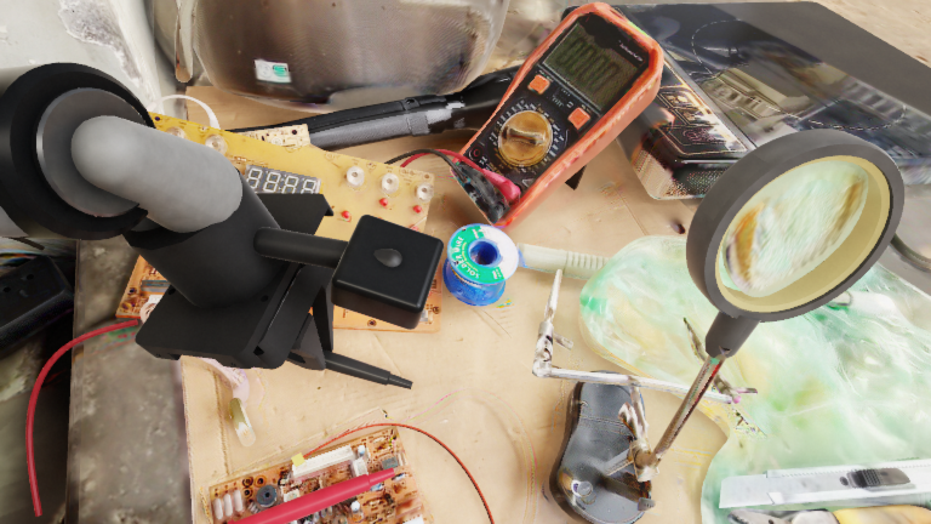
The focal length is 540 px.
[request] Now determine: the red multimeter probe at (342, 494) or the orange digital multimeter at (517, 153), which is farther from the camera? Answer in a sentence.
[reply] For the red multimeter probe at (342, 494) versus the orange digital multimeter at (517, 153), the deeper object is the orange digital multimeter.
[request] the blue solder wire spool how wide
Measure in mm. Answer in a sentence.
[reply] The span of the blue solder wire spool from edge to edge is 50 millimetres.
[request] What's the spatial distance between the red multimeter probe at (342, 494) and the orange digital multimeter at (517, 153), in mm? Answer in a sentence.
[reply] The distance from the red multimeter probe at (342, 494) to the orange digital multimeter at (517, 153) is 268 millimetres.
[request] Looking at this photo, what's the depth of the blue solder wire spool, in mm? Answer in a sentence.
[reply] Measured from the camera, the blue solder wire spool is 423 millimetres away.
